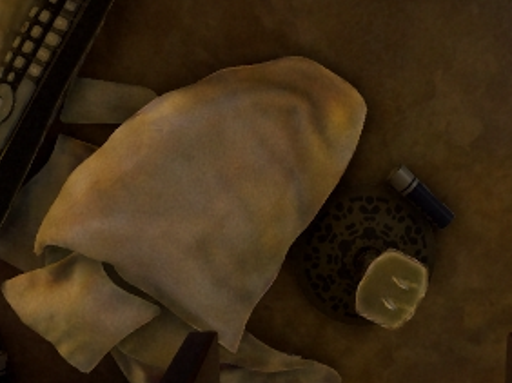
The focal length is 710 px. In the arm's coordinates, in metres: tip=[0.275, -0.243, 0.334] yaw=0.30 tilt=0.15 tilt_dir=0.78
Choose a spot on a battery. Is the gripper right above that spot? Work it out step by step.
Battery: pixel (436, 215)
Spot straight below the gripper: (297, 212)
Error right in the picture ≈ 0.091 m
Error up in the picture ≈ -0.005 m
Picture right, in the arm's axes = (cos(yaw), sin(yaw)) = (cos(0.30), sin(0.30)) = (0.955, 0.296)
Picture up, in the arm's axes = (-sin(yaw), cos(yaw)) = (-0.296, 0.955)
Move = error right × picture right + error up × picture up = 0.091 × (0.955, 0.296) + (-0.005) × (-0.296, 0.955) = (0.088, 0.022) m
Goal = tip + move = (0.275, -0.243) + (0.088, 0.022) = (0.363, -0.221) m
Distance to move = √(0.088² + 0.022²) = 0.091 m
Lined up (within 0.02 m)? 0.091 ≥ 0.02, so no
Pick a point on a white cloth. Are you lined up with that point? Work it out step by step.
White cloth: pixel (255, 186)
Spot straight below the gripper: (297, 212)
Error right in the picture ≈ -0.025 m
Error up in the picture ≈ 0.018 m
Picture right, in the arm's axes = (cos(yaw), sin(yaw)) = (cos(0.30), sin(0.30)) = (0.955, 0.296)
Picture up, in the arm's axes = (-sin(yaw), cos(yaw)) = (-0.296, 0.955)
Move = error right × picture right + error up × picture up = -0.025 × (0.955, 0.296) + 0.018 × (-0.296, 0.955) = (-0.029, 0.010) m
Goal = tip + move = (0.275, -0.243) + (-0.029, 0.010) = (0.246, -0.233) m
Distance to move = √((-0.029)² + 0.010²) = 0.031 m
Lined up (within 0.02 m)? 0.031 ≥ 0.02, so no
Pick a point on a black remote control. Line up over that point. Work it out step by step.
Black remote control: pixel (68, 15)
Spot straight below the gripper: (297, 212)
Error right in the picture ≈ -0.124 m
Error up in the picture ≈ 0.114 m
Picture right, in the arm's axes = (cos(yaw), sin(yaw)) = (cos(0.30), sin(0.30)) = (0.955, 0.296)
Picture up, in the arm's axes = (-sin(yaw), cos(yaw)) = (-0.296, 0.955)
Move = error right × picture right + error up × picture up = -0.124 × (0.955, 0.296) + 0.114 × (-0.296, 0.955) = (-0.152, 0.072) m
Goal = tip + move = (0.275, -0.243) + (-0.152, 0.072) = (0.123, -0.171) m
Distance to move = √((-0.152)² + 0.072²) = 0.168 m
Already lined up (within 0.02 m)? 0.168 ≥ 0.02, so no
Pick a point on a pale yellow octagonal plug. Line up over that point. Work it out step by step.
Pale yellow octagonal plug: pixel (398, 296)
Spot straight below the gripper: (297, 212)
Error right in the picture ≈ 0.050 m
Error up in the picture ≈ -0.037 m
Picture right, in the arm's axes = (cos(yaw), sin(yaw)) = (cos(0.30), sin(0.30)) = (0.955, 0.296)
Picture up, in the arm's axes = (-sin(yaw), cos(yaw)) = (-0.296, 0.955)
Move = error right × picture right + error up × picture up = 0.050 × (0.955, 0.296) + (-0.037) × (-0.296, 0.955) = (0.059, -0.021) m
Goal = tip + move = (0.275, -0.243) + (0.059, -0.021) = (0.334, -0.264) m
Distance to move = √(0.059² + (-0.021)²) = 0.063 m
Already lined up (within 0.02 m)? 0.063 ≥ 0.02, so no
